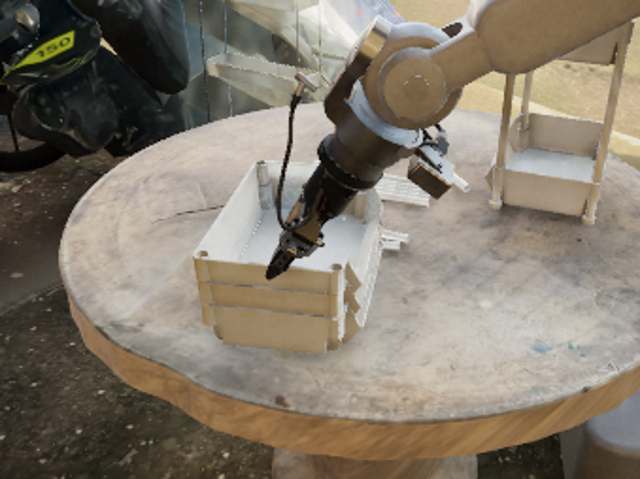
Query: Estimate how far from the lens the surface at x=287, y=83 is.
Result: 2.21 m
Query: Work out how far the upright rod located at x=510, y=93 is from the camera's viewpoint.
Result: 1.13 m
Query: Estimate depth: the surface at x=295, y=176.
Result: 1.08 m
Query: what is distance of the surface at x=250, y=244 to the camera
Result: 1.02 m
